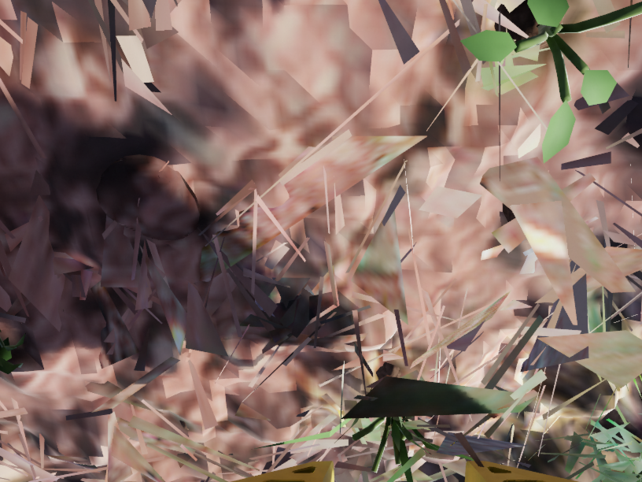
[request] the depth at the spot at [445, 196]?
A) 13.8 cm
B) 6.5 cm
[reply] A
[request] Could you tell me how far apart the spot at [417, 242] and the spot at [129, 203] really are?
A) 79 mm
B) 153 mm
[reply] A
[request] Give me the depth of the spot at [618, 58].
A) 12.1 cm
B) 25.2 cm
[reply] A
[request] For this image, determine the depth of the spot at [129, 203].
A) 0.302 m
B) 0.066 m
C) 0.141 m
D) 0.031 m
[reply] C
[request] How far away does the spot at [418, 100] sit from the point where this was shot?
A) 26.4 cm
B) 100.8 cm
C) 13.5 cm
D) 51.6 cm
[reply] C
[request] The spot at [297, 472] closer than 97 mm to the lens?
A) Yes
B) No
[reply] B
